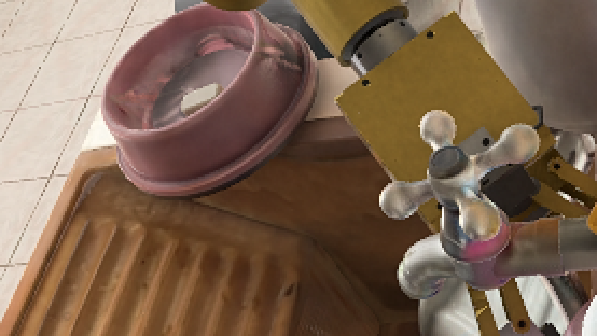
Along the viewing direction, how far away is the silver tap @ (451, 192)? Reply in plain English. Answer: The camera is separated from the silver tap @ (451, 192) by 266 millimeters.
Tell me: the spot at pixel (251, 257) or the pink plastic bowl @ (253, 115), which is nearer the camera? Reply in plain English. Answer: The spot at pixel (251, 257) and the pink plastic bowl @ (253, 115) differ in depth, and the closer of them is the pink plastic bowl @ (253, 115).
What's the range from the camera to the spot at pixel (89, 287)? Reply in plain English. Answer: The distance between the camera and the spot at pixel (89, 287) comes out to 728 millimeters.
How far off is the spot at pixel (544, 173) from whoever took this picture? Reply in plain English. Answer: In camera coordinates, the spot at pixel (544, 173) has a depth of 396 millimeters.
